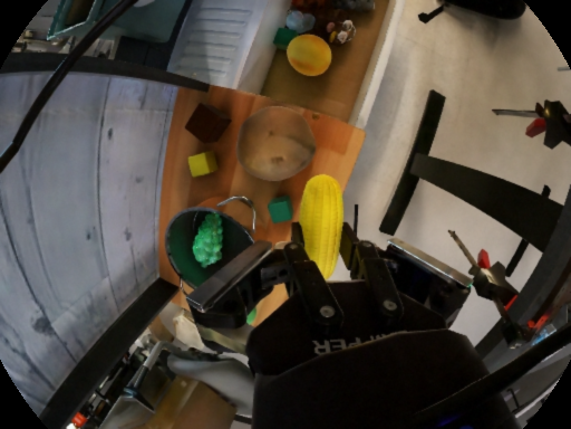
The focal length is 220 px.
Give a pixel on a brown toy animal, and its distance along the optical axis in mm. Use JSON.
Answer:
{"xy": [334, 28], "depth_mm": 229}

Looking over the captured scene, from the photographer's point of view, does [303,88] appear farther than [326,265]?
Yes

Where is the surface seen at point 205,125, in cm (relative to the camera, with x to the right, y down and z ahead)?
(-8.7, -9.7, 21.8)

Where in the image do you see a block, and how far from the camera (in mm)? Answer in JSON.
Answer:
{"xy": [204, 118], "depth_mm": 215}

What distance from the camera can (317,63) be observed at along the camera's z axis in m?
0.247

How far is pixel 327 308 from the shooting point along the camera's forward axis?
7.3 centimetres

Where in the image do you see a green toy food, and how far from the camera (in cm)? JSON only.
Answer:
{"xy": [207, 231], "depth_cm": 27.3}

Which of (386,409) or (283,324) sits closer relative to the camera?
(386,409)

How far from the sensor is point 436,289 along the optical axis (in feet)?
0.272

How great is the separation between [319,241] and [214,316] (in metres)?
0.095

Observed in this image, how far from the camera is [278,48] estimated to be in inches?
11.50

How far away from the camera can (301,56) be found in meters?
0.243

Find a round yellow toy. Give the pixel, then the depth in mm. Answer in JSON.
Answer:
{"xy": [301, 55], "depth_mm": 242}

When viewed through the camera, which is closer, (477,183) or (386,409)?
(386,409)

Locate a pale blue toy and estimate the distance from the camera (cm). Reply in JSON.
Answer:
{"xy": [303, 20], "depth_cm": 23.2}

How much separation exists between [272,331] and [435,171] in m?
0.695

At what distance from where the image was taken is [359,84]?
0.913 feet

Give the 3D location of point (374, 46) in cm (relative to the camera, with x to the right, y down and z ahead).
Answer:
(13.6, -25.7, 25.0)

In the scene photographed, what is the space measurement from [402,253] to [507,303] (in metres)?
0.293

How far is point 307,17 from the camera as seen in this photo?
0.229 m

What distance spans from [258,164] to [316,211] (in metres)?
0.095

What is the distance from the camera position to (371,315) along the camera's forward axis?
0.076 metres
